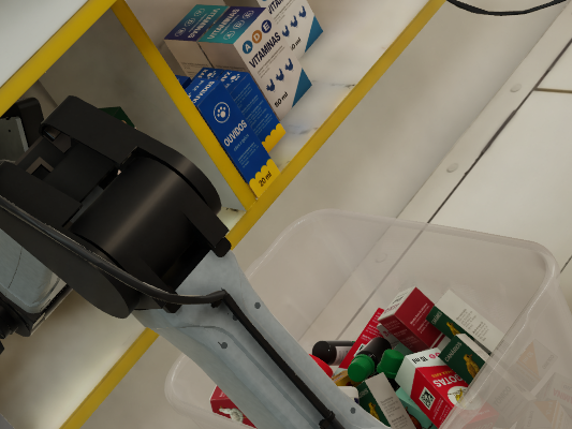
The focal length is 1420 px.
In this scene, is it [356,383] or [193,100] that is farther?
[356,383]

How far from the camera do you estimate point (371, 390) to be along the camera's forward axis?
4.268 feet

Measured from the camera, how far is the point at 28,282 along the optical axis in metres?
1.01

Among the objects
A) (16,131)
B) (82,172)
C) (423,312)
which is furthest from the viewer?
(423,312)

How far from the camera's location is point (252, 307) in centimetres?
87.6

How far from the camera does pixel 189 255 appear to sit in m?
0.88

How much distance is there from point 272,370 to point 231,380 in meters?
0.03

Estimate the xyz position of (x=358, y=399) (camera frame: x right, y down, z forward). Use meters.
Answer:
(0.068, 0.171, 1.313)

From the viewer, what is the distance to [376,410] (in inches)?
51.20

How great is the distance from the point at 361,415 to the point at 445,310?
44.2 centimetres

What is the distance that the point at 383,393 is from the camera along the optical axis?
1307mm

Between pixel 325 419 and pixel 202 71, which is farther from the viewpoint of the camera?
pixel 202 71

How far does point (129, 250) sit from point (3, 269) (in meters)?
0.22

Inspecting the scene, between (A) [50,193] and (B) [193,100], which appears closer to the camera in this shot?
(A) [50,193]

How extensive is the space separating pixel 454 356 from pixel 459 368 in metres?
0.01

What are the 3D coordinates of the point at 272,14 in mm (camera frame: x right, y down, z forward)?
(-14, -204, 1446)

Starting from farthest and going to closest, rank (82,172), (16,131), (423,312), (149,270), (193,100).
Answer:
(423,312) → (193,100) → (16,131) → (82,172) → (149,270)

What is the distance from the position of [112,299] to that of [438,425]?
0.53m

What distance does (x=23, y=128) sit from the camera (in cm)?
114.9

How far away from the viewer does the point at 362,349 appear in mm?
1381

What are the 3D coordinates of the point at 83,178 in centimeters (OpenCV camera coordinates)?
(-12.7, -2.3, 89.2)

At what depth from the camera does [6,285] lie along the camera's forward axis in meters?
1.03

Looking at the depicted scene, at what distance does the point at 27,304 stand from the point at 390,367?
1.380 ft
